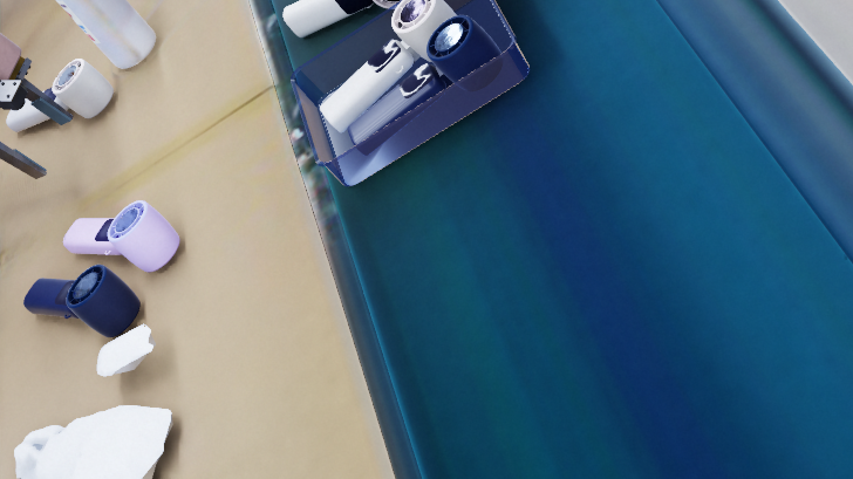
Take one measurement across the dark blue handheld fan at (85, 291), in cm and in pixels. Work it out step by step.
True size ≈ 5.5 cm
Edge pixels: (77, 318), (94, 265)
Size in pixels = √((94 - 77)² + (318 - 265)²) = 56 px
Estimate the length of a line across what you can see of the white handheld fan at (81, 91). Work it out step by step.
True size ≈ 7.3 cm
Edge pixels: (59, 72), (102, 110)
Size in pixels = √((102 - 59)² + (110 - 72)²) = 57 px
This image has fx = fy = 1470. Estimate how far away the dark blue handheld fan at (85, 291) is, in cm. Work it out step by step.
Depth = focal length · true size / size in pixels = 1470 · 5.5 / 56 = 144.4 cm
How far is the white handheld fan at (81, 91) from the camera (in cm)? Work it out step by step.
Depth = focal length · true size / size in pixels = 1470 · 7.3 / 57 = 188.3 cm
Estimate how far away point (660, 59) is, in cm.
127.2
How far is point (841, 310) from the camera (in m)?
1.004
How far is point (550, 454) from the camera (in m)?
1.064
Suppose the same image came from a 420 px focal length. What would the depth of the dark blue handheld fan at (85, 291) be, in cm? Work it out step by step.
Depth = focal length · true size / size in pixels = 420 · 5.5 / 56 = 41.2 cm
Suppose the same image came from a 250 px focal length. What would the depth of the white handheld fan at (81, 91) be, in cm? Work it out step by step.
Depth = focal length · true size / size in pixels = 250 · 7.3 / 57 = 32.0 cm
